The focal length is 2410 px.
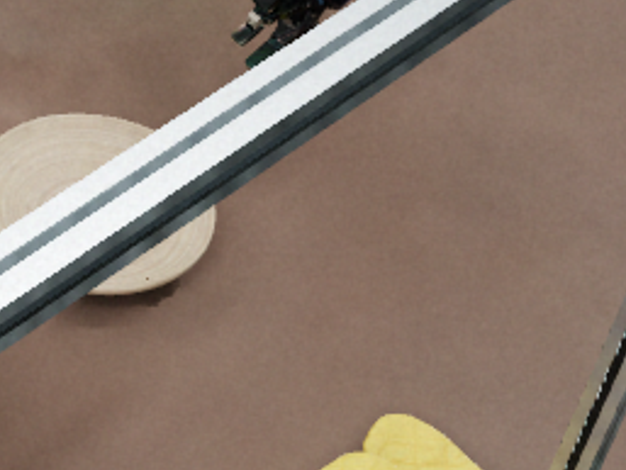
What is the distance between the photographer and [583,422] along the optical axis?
2.48 meters

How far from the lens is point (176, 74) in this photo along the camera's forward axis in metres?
3.16

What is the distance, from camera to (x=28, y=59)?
10.238 ft

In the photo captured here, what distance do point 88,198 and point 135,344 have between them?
4.959 ft

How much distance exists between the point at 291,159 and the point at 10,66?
381mm

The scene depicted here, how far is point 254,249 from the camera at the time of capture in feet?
9.71

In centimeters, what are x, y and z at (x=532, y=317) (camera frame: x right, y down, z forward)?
(26.5, 10.1, 297.3)

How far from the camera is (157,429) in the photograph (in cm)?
273.0

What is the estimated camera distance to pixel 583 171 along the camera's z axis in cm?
317.6

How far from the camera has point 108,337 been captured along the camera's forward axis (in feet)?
9.23

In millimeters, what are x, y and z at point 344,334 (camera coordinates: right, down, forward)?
(38, 119, 2891)

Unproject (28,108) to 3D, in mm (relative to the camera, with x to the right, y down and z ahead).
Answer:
(-361, -162, 3057)

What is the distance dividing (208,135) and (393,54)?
0.14 metres

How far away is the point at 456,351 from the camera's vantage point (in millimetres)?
2908

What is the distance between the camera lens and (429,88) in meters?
3.23
